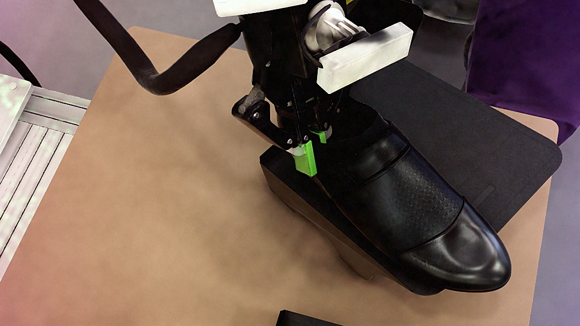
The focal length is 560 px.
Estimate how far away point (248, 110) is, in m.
0.459
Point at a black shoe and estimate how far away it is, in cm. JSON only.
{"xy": [429, 218], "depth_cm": 49.7}
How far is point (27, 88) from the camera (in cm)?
91.3
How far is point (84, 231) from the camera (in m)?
0.688
